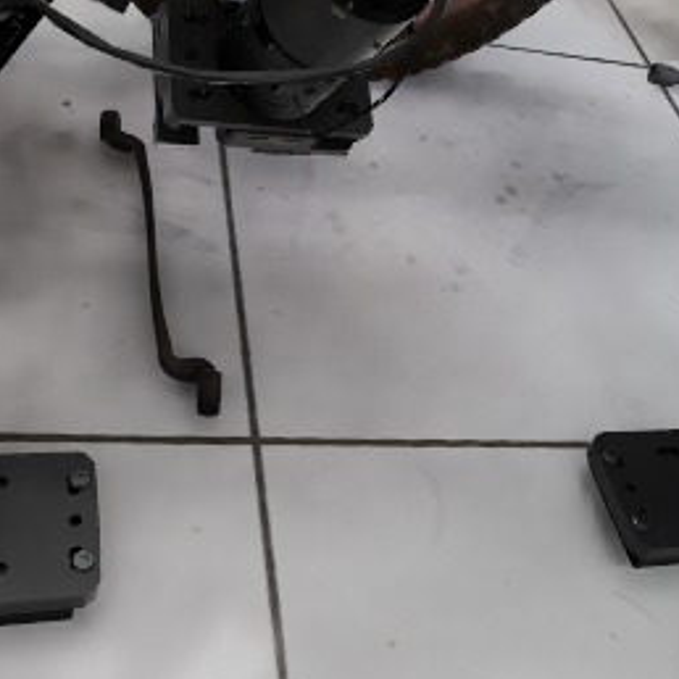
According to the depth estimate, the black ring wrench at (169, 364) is 55.5 centimetres from the camera.
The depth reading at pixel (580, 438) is 61.6 centimetres.
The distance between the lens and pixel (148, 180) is 63.4 centimetres.
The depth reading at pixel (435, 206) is 71.8 centimetres.
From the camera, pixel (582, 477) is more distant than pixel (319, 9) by 19.9 centimetres.
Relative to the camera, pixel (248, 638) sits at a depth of 49.0 centimetres.
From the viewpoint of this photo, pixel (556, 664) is 52.1 centimetres away.
